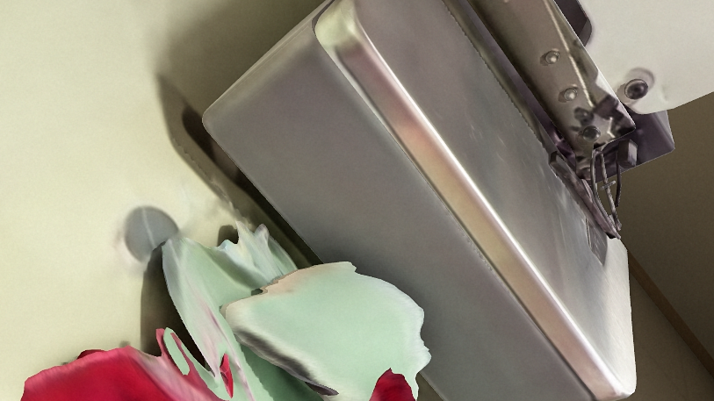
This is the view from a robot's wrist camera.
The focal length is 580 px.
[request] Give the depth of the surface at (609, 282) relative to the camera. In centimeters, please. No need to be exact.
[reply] Roughly 30 cm from the viewpoint.
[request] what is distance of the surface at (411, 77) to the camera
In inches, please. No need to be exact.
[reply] Looks like 9 in.
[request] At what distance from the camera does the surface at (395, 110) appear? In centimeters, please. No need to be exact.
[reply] 21 cm from the camera.
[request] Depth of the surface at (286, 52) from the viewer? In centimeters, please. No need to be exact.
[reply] Approximately 21 cm.
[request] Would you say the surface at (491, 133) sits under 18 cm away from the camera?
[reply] Nope.
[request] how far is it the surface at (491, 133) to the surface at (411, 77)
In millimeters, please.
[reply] approx 58 mm
